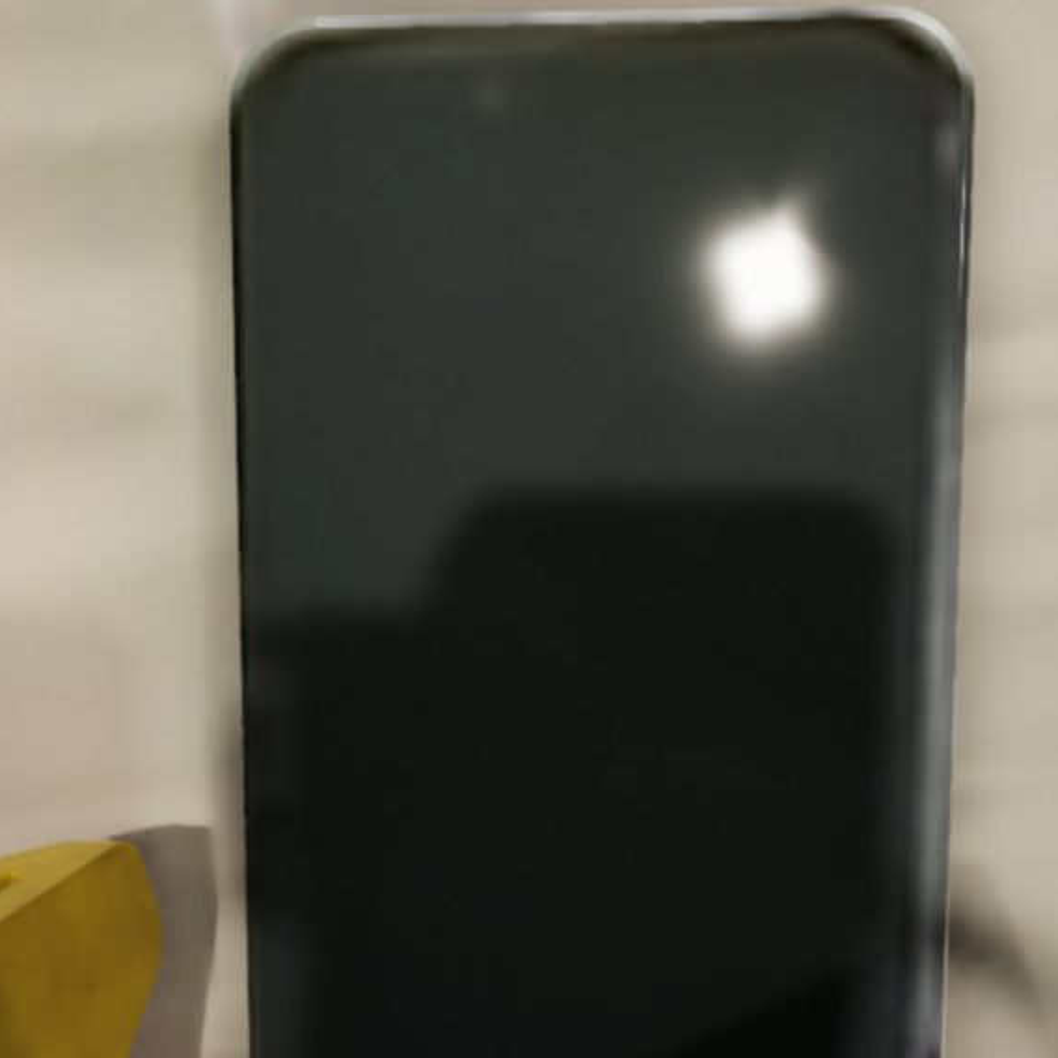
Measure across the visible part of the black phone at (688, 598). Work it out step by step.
Real size ≈ 6.9 cm
Edges: (240, 598), (959, 598)
Apparent size = 959 - 240 = 719 px
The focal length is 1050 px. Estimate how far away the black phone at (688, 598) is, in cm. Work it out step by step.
Distance = focal length · real size / apparent size = 1050 · 6.9 / 719 = 10.1 cm
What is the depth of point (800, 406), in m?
0.098
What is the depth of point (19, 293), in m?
0.111
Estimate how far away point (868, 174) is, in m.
0.096
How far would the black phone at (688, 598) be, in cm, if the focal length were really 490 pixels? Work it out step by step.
Distance = focal length · real size / apparent size = 490 · 6.9 / 719 = 4.7 cm
